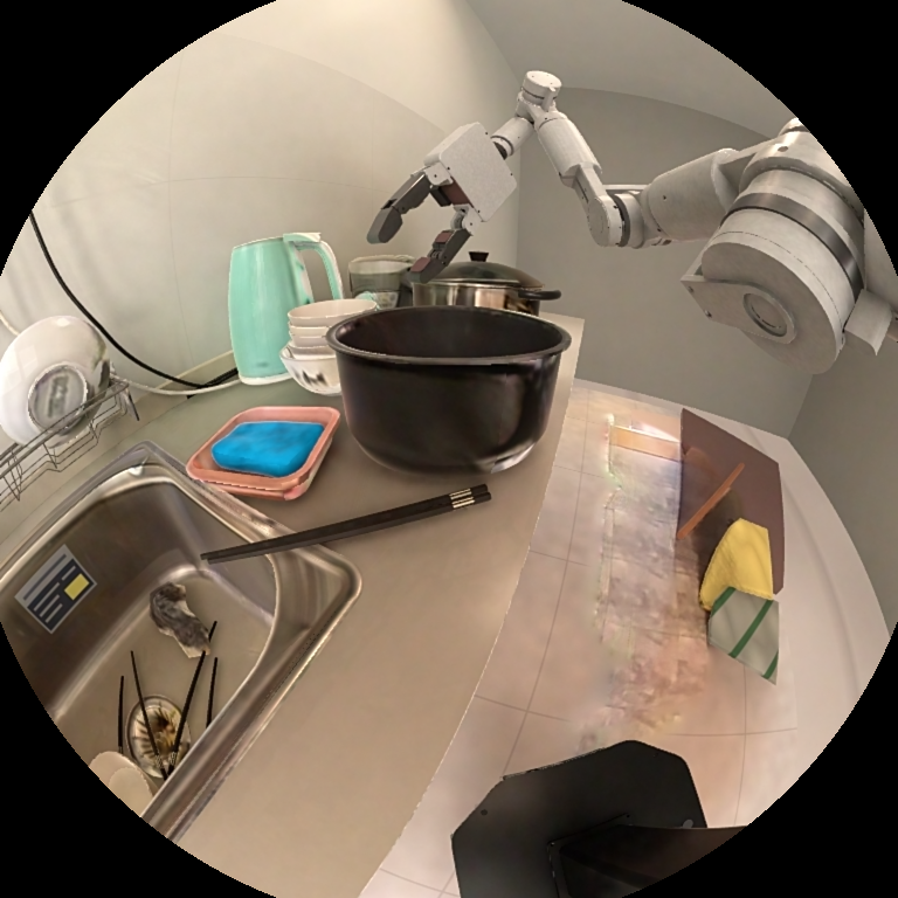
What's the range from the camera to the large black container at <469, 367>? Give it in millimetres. 218 mm
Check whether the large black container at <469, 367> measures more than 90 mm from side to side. yes
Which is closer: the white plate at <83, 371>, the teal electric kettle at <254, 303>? the white plate
